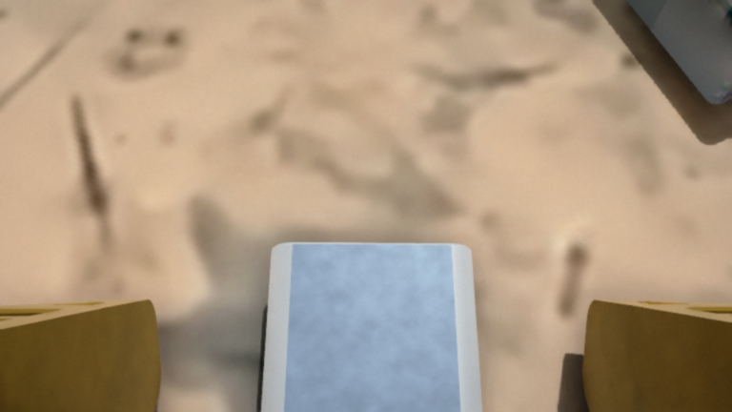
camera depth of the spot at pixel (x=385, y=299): 97mm.
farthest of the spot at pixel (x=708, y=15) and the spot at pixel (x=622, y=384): The spot at pixel (x=708, y=15).
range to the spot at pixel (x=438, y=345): 95mm.
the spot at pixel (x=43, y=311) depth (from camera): 81mm.
